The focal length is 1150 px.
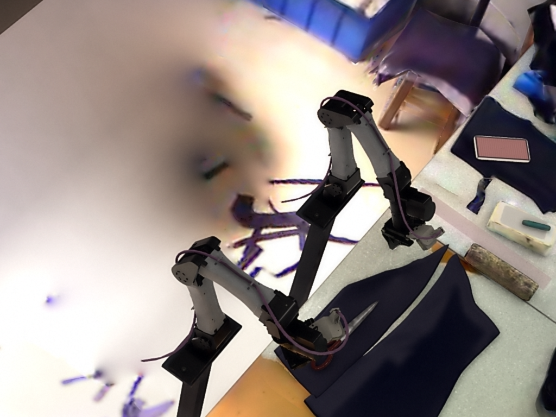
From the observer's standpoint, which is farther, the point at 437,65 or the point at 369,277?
the point at 437,65

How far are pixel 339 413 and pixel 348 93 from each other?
0.84 m

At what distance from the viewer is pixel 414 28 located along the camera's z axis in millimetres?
4416

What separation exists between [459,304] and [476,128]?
25.18 inches

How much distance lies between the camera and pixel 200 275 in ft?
9.09

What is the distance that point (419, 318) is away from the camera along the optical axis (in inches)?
125.15

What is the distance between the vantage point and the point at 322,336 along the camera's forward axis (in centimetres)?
265.8

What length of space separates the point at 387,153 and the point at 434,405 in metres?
0.68

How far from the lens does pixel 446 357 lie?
3.13 meters

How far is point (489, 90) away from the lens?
170.42 inches

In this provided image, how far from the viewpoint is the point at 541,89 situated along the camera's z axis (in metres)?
3.68

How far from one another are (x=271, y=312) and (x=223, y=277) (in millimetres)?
138

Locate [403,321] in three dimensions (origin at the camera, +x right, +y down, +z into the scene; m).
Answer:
(0.345, 0.311, 3.168)

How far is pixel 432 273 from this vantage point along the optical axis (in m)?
3.27

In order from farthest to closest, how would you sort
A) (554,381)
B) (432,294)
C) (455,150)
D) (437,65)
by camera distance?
(437,65), (455,150), (432,294), (554,381)

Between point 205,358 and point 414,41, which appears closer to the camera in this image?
point 205,358

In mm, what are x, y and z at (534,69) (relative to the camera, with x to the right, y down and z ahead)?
(834, -454, 3759)

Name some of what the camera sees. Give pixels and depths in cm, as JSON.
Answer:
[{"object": "pinkish flat rectangle", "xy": [485, 146], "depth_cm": 353.7}, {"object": "purple cloth", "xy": [453, 64], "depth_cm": 430.8}, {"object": "mottled rectangular block", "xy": [499, 270], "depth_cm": 327.0}, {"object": "cream box", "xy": [537, 239], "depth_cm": 334.2}, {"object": "wooden stool", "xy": [419, 82], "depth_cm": 431.3}, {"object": "large navy cloth panel", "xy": [427, 337], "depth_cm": 315.0}]
